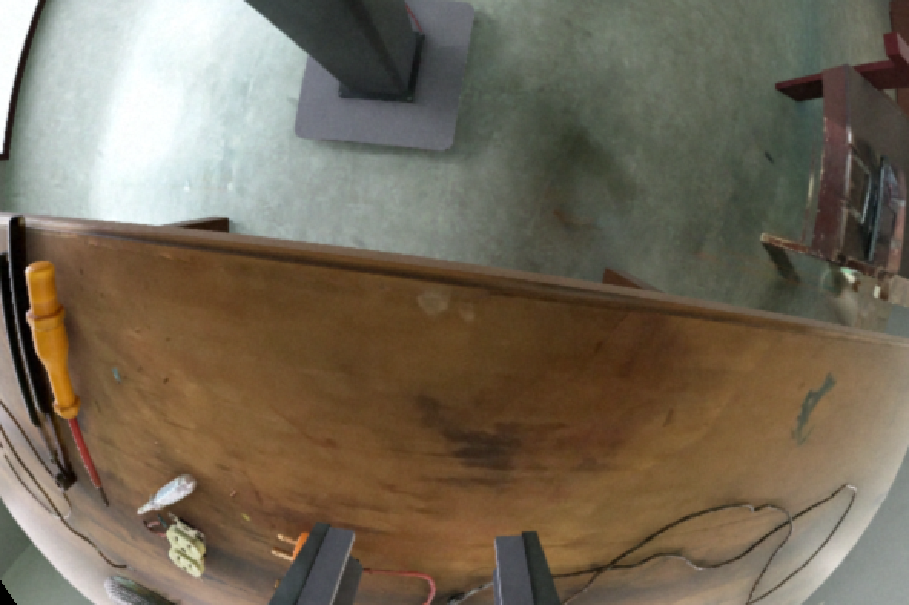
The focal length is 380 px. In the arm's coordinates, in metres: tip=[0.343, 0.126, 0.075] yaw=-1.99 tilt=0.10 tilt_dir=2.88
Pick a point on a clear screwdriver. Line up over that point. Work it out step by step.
Clear screwdriver: at (163, 495)
Where the gripper would land: (437, 409)
Gap right in the image ≈ -0.203 m
Gap up in the image ≈ -0.089 m
Image right, in the arm's axes = (cos(yaw), sin(yaw)) = (cos(-1.99), sin(-1.99)) = (-0.407, -0.913)
Image up, in the arm's axes = (-sin(yaw), cos(yaw)) = (0.913, -0.407)
Move = gap right × image right + gap up × image up = -0.203 × (-0.407, -0.913) + (-0.089) × (0.913, -0.407) = (0.001, 0.222) m
Goal = tip + move = (0.343, 0.126) + (0.001, 0.222) = (0.344, 0.348) m
Distance to move = √(0.001² + 0.222²) = 0.222 m
Lined up before moving (within 0.02 m)? 0.222 ≥ 0.02, so no
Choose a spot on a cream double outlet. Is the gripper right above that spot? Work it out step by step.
Cream double outlet: at (192, 553)
Where the gripper would land: (437, 409)
Gap right in the image ≈ -0.203 m
Gap up in the image ≈ -0.153 m
Image right, in the arm's axes = (cos(yaw), sin(yaw)) = (cos(-1.99), sin(-1.99)) = (-0.407, -0.913)
Image up, in the arm's axes = (-sin(yaw), cos(yaw)) = (0.913, -0.407)
Move = gap right × image right + gap up × image up = -0.203 × (-0.407, -0.913) + (-0.153) × (0.913, -0.407) = (-0.057, 0.248) m
Goal = tip + move = (0.343, 0.126) + (-0.057, 0.248) = (0.286, 0.374) m
Distance to move = √((-0.057)² + 0.248²) = 0.254 m
Lined up (within 0.02 m)? 0.254 ≥ 0.02, so no
